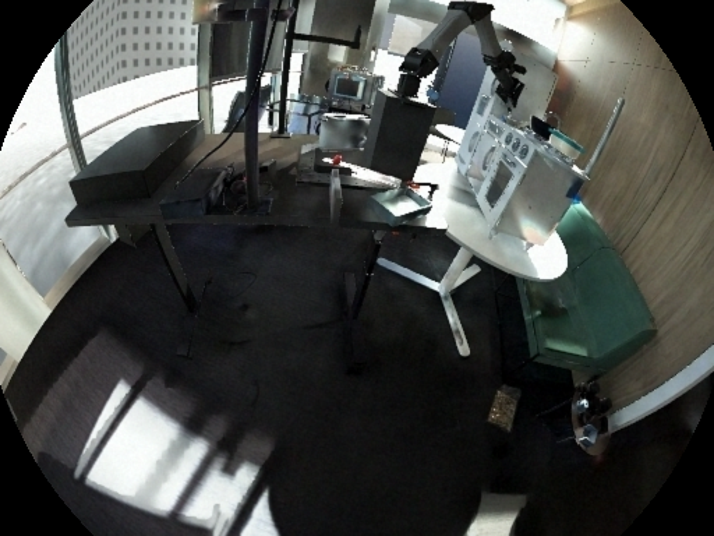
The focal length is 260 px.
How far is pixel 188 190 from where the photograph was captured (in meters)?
0.49

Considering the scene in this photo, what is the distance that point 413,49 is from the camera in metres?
0.52

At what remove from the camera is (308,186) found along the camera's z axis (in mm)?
655

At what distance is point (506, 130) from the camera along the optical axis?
2.782ft

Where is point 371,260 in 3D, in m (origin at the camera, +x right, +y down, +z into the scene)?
(0.059, -0.031, 1.048)

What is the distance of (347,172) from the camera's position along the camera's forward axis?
0.70m

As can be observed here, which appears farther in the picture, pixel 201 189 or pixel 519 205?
pixel 519 205

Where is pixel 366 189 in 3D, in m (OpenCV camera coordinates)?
(0.025, -0.216, 0.685)

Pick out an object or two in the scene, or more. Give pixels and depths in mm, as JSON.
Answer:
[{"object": "open square box", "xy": [402, 208], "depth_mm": 650}]

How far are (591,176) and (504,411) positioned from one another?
226.7cm

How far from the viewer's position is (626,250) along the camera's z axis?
1.15 metres

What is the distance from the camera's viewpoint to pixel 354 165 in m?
0.71

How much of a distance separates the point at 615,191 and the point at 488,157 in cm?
158.9

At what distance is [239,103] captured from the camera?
4.793 ft

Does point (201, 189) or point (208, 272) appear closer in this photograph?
point (201, 189)

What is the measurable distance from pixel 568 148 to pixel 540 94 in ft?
1.90

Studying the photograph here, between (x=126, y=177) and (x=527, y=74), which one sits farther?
(x=527, y=74)

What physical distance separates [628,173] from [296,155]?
2.44 m
